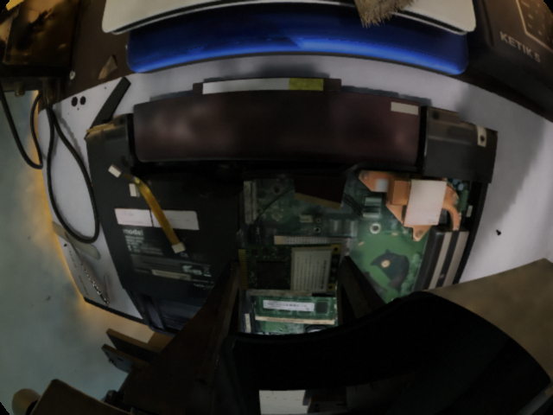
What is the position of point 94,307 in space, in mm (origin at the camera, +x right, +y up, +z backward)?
(-349, -192, -322)

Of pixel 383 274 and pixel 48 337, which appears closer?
pixel 383 274

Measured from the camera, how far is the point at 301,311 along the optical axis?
0.183 m

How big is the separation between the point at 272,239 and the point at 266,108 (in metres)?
0.093

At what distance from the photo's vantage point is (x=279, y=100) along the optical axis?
0.127m

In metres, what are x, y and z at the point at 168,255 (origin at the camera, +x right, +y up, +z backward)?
(-0.086, -0.039, -0.171)

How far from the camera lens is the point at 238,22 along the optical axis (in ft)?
0.354

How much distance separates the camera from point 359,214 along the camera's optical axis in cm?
15.1

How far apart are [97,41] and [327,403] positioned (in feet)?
1.696

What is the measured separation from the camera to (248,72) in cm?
14.9

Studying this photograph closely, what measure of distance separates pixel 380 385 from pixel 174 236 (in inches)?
6.12

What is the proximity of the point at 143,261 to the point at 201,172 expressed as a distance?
0.095 metres

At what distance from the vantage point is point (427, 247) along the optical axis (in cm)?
15.7

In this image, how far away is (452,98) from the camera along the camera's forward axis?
133 millimetres

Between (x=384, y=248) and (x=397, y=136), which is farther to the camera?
(x=384, y=248)

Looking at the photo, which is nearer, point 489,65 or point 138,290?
point 489,65

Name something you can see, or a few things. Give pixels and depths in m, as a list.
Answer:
- black strip (113, 102): 0.161 m
- dark long bar (192, 134): 0.140 m

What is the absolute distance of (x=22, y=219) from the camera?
18.2 cm
